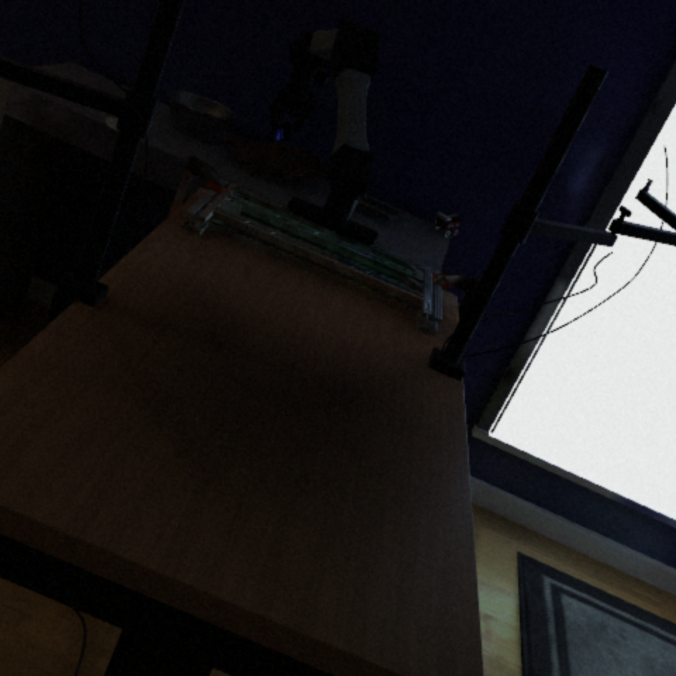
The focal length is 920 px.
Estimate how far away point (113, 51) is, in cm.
262.2
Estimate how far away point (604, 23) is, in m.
2.324
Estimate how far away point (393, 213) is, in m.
2.421
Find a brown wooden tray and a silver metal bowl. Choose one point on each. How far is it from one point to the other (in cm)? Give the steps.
Brown wooden tray: at (272, 152), depth: about 246.3 cm
Silver metal bowl: at (203, 123), depth: about 238.1 cm
Gap across the image: about 18.8 cm
Depth gap = 246.3 - 238.1 = 8.2 cm
Distance = sqrt(gap across the image^2 + depth gap^2) = sqrt(18.8^2 + 8.2^2) = 20.5 cm
